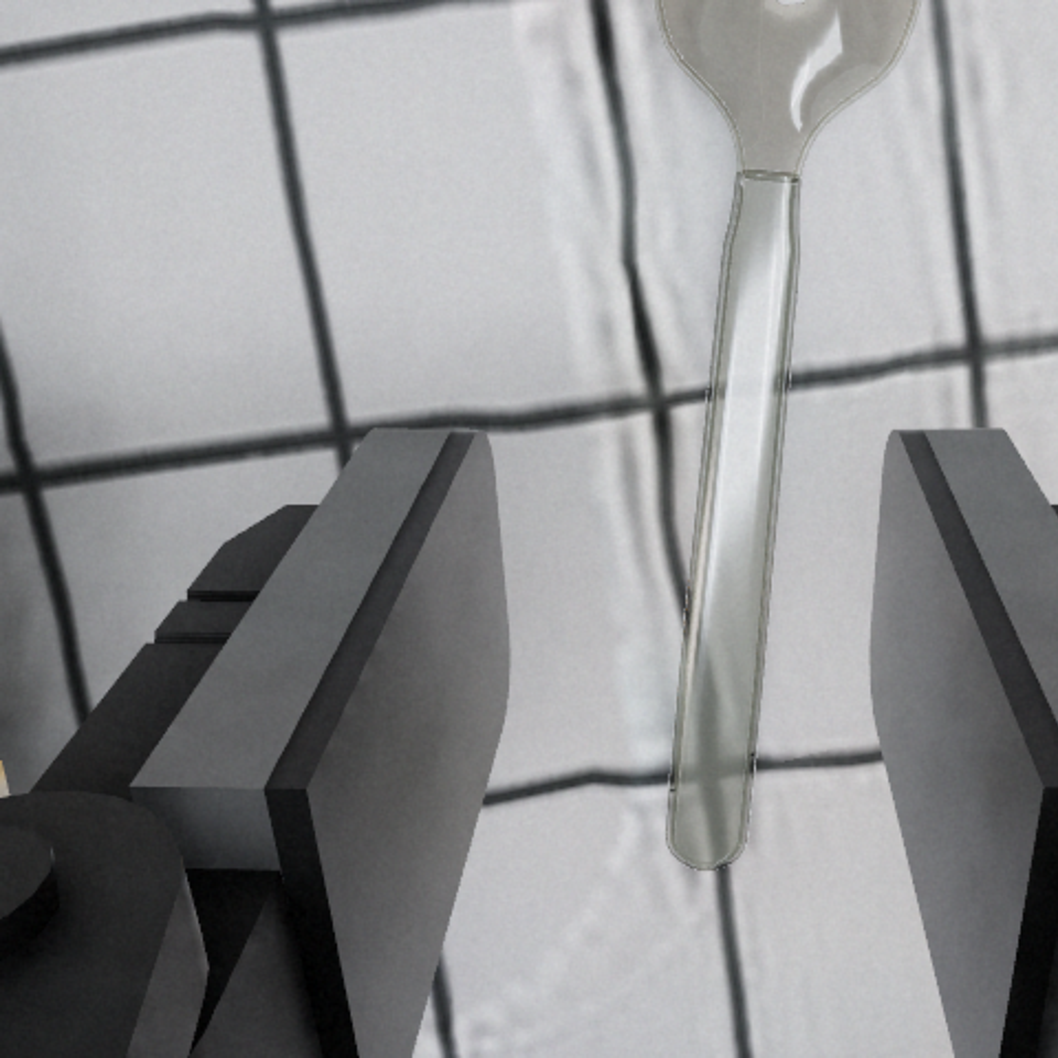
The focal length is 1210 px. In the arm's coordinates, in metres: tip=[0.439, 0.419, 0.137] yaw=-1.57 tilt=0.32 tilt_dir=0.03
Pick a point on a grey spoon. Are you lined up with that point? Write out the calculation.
Grey spoon: at (757, 84)
Where the gripper would land: (701, 478)
Offset right in the picture: about 0.006 m
Offset up in the picture: about 0.044 m
Picture right, in the arm's axes = (cos(yaw), sin(yaw)) = (cos(-1.57), sin(-1.57)) = (0.001, -1.000)
Picture up, in the arm's axes = (-sin(yaw), cos(yaw)) = (1.000, 0.001)
Move = offset right * picture right + offset up * picture up = 0.006 * (0.001, -1.000) + 0.044 * (1.000, 0.001) = (0.044, -0.006) m
Target = tip + move = (0.439, 0.419) + (0.044, -0.006) = (0.483, 0.413) m
Length of the move = sqrt(0.044^2 + (-0.006)^2) = 0.044 m
Lined up (within 0.02 m)? 0.044 >= 0.02, so no
